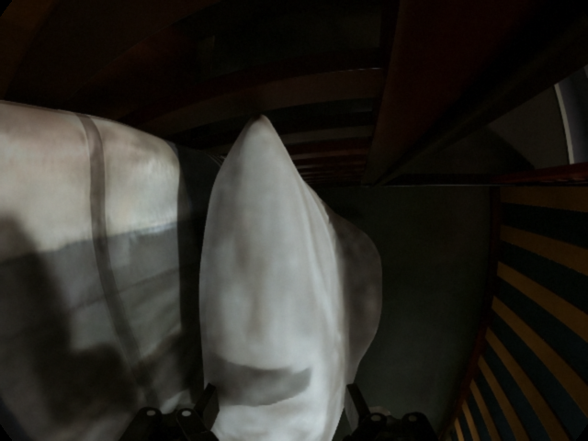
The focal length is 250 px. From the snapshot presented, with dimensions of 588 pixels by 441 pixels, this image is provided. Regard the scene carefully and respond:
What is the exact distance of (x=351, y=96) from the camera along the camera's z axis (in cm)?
13.3

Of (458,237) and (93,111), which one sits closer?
(93,111)

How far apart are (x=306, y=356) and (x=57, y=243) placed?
0.516ft

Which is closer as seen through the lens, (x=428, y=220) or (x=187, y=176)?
(x=187, y=176)

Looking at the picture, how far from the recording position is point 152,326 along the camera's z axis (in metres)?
0.12

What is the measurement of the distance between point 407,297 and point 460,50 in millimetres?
1096

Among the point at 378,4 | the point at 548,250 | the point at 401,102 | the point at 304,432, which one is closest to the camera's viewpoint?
the point at 401,102

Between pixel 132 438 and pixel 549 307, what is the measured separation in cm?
92.5

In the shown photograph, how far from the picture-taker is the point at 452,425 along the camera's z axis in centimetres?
85.2

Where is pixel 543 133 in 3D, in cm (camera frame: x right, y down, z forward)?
(125.7, -43.8, 72.6)

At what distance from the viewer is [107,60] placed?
6.2cm

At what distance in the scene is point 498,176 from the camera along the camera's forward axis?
0.68 metres

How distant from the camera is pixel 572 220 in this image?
1.167ft

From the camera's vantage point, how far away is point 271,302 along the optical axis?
0.412ft

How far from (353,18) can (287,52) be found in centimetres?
39.1

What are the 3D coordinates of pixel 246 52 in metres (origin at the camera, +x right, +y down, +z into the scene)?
(-0.247, -0.874, 1.064)

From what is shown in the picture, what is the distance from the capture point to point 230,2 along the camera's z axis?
79.4 centimetres
